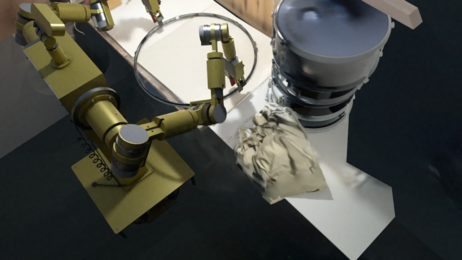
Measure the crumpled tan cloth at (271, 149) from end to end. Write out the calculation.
Real size ≈ 38.1 cm
Edge pixels: (257, 113), (290, 196)
Size in pixels = sqrt((290 - 257)^2 + (196 - 113)^2) = 89 px
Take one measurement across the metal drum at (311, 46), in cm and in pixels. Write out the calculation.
Real size ≈ 40.0 cm
Edge pixels: (271, 46), (383, 46)
Size in pixels = 383 - 271 = 112 px
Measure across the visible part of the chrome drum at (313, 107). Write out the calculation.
Real size ≈ 36.2 cm
Edge pixels: (267, 92), (347, 118)
Size in pixels = sqrt((347 - 267)^2 + (118 - 92)^2) = 84 px
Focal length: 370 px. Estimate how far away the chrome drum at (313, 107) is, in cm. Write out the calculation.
Distance from the camera = focal length * real size / size in pixels = 370 * 36.2 / 84 = 159.5 cm
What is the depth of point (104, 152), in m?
1.661
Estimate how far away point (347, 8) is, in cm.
126.9
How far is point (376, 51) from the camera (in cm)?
116.3
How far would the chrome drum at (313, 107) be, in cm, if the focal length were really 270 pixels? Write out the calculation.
Distance from the camera = focal length * real size / size in pixels = 270 * 36.2 / 84 = 116.4 cm
